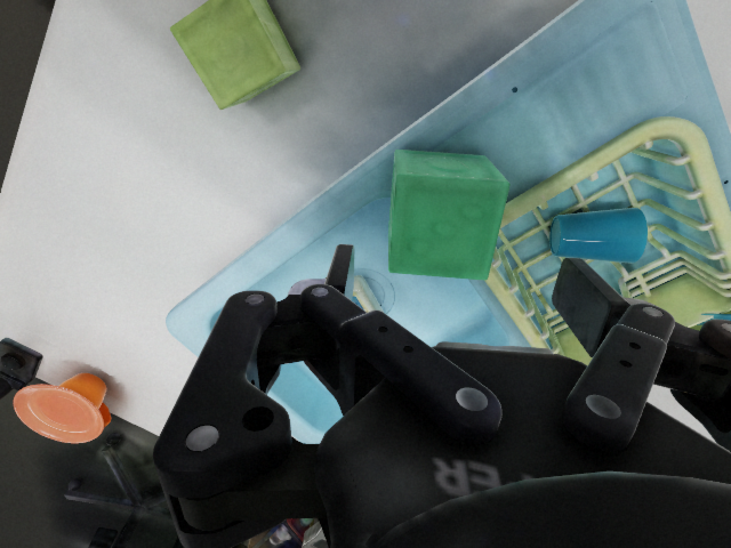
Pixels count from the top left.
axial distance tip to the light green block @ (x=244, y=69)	12.7 centimeters
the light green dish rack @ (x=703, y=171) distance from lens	21.9 centimeters
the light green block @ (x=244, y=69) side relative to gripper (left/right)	Left
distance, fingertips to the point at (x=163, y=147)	28.8 centimeters
